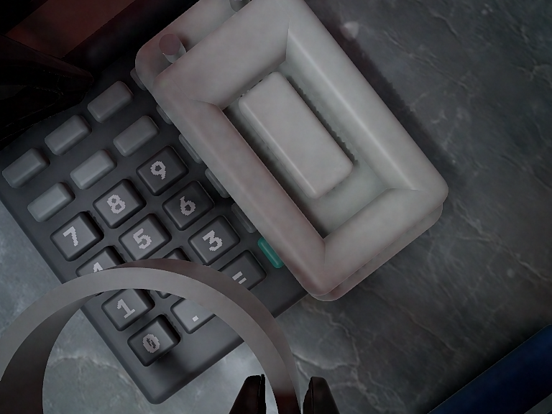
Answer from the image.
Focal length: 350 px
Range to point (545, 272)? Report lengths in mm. Approximately 152 mm.
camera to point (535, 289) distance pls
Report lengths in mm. It's roughly 152 mm from the lens.
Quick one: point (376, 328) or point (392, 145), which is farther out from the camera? Point (376, 328) is farther.
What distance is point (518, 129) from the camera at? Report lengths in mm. The depth is 152 mm.
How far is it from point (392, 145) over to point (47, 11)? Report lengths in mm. Roughly 139 mm in a straight line.
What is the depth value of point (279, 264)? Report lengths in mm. Point (279, 264) sits about 139 mm away.
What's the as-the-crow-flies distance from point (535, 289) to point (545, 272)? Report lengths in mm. approx 8 mm
